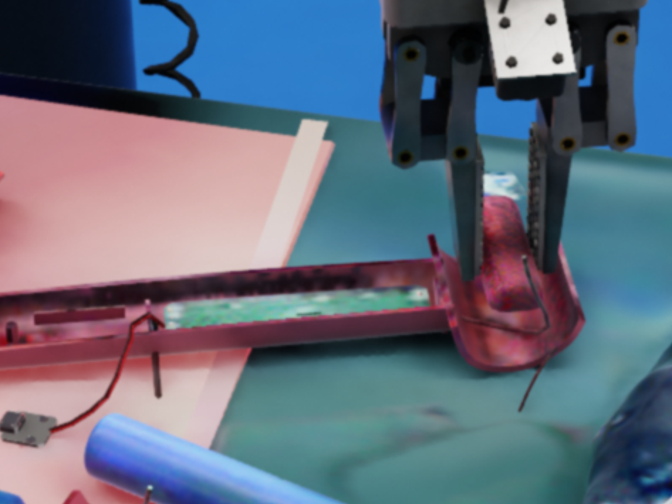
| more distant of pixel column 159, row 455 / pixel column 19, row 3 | Pixel column 19, row 3. |
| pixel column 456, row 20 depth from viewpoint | 101.7 cm. |
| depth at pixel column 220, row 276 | 111.7 cm. |
